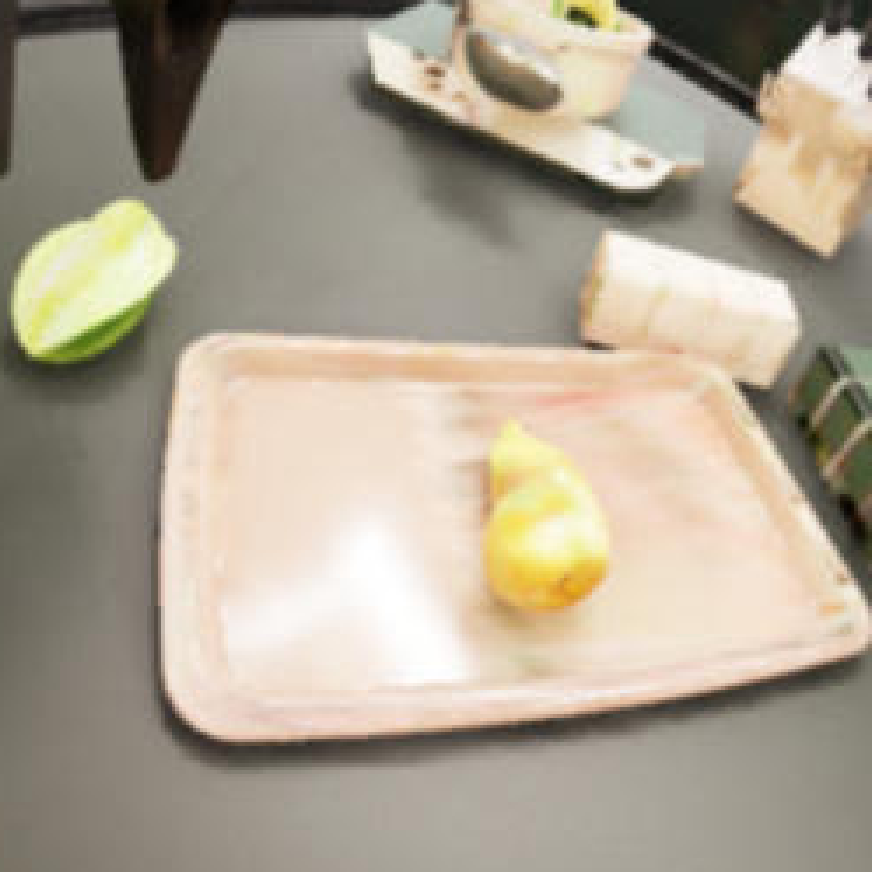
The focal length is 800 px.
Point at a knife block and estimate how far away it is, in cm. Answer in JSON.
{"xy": [789, 190], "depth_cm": 48.5}
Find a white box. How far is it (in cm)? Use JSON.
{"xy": [642, 302], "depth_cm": 32.9}
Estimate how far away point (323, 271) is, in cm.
33.1
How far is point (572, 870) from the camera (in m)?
0.164
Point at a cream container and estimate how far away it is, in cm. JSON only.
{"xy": [572, 82], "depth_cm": 43.1}
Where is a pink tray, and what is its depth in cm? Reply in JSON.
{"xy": [383, 495], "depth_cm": 24.4}
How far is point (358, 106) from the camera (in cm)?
47.7
